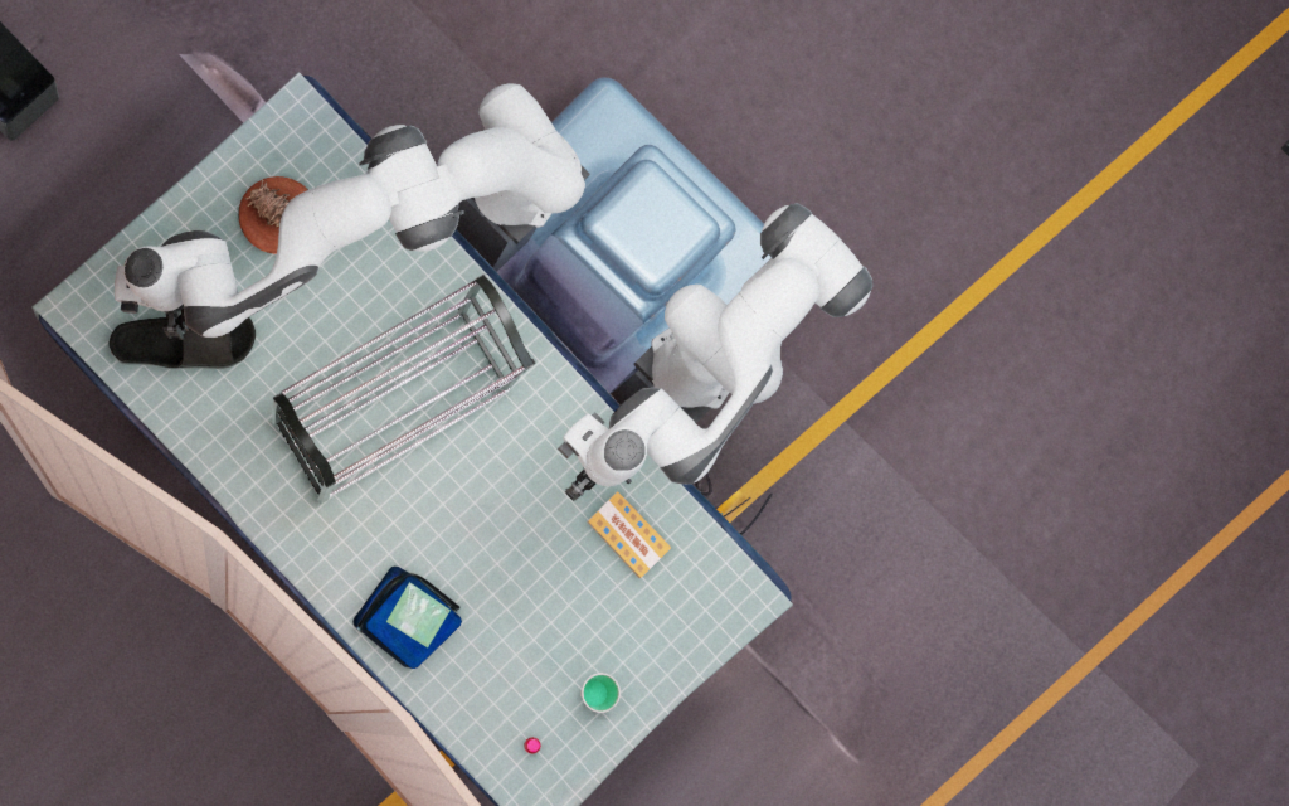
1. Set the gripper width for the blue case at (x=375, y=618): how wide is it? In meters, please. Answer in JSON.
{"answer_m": 0.17}
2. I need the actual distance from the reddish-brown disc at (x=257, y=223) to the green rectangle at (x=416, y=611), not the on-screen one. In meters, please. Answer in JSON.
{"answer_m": 0.81}
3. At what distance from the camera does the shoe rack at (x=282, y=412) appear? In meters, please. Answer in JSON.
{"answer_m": 4.09}
